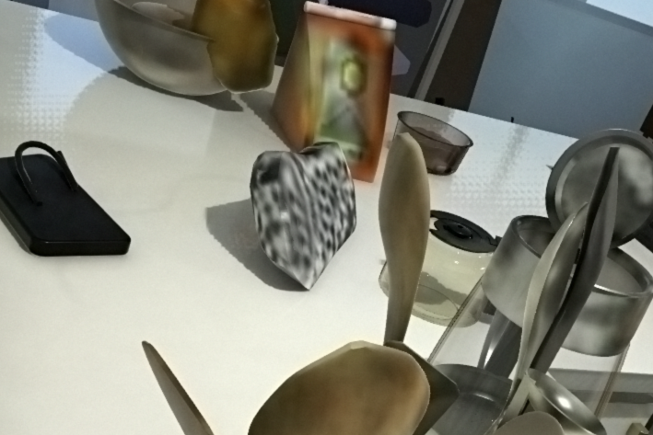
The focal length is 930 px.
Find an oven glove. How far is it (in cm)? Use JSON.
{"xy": [301, 190], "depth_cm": 99.8}
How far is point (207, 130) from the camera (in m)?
1.31
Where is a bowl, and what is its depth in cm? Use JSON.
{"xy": [183, 67], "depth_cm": 131.3}
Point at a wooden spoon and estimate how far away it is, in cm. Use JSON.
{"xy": [345, 390], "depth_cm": 30.3}
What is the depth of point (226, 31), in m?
1.28
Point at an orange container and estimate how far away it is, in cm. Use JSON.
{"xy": [354, 60], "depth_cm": 133.4}
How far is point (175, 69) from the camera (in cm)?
131.6
